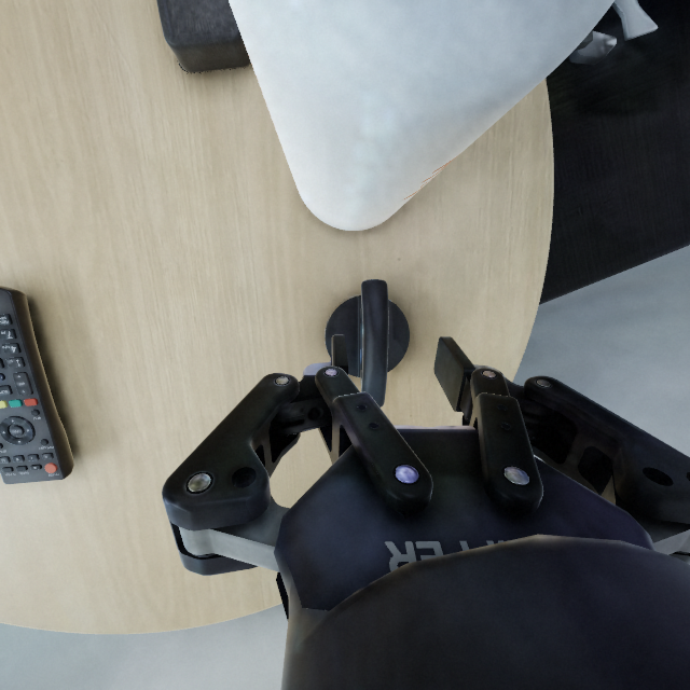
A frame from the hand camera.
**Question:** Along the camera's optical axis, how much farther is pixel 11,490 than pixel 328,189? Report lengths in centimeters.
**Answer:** The gap is 14.7 centimeters.

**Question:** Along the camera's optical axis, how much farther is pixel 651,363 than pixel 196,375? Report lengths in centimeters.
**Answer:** The gap is 21.8 centimeters.

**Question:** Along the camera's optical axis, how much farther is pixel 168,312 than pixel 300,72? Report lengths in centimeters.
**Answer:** The gap is 19.6 centimeters.

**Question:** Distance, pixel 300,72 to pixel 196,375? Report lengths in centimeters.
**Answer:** Close to 25.4 centimeters.

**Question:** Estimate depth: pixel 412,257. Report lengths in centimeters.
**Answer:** That's 26.2 centimeters.

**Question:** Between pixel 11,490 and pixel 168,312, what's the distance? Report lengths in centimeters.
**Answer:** Estimated: 22.5 centimeters.

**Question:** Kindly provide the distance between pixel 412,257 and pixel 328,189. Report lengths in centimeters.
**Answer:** Straight line: 13.5 centimeters.

